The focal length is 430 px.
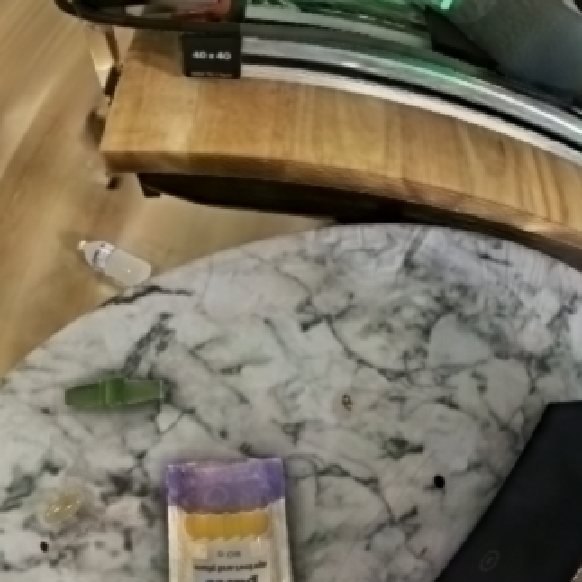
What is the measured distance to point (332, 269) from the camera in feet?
0.996

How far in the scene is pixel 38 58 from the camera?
1221 millimetres

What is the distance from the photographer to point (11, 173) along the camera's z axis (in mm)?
1078

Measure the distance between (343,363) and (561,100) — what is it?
0.267 metres

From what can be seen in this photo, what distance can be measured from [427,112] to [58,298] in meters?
0.991

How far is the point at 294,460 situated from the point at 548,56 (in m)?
0.332

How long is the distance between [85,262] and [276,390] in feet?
3.042

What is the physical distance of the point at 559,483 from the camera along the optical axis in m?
0.222

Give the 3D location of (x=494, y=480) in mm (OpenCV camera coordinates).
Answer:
(158, 132, 279)

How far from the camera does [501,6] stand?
231 millimetres

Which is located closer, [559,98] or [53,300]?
[559,98]

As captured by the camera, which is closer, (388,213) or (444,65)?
(444,65)

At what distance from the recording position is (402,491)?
26.7 cm

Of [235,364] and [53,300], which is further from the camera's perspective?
[53,300]

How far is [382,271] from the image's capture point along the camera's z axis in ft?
1.015

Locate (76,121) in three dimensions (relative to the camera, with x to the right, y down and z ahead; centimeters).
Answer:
(-62.5, -55.1, 115.3)

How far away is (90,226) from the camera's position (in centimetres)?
106.0
